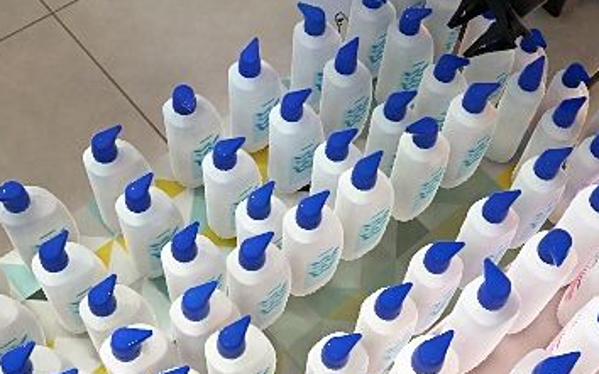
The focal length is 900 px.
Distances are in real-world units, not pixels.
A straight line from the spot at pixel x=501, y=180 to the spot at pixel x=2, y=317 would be 0.86 m long.
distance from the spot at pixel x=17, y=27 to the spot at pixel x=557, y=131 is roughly 1.50 m
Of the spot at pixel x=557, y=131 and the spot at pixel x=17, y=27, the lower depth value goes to the spot at pixel x=557, y=131.
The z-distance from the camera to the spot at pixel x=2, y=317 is 1.22 m.
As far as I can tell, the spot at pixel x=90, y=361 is 1.39 m from the camera.
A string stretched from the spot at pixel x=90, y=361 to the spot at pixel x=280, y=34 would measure 1.24 m.
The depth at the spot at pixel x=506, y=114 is 1.48 m.
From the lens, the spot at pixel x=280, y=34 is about 2.40 m away.
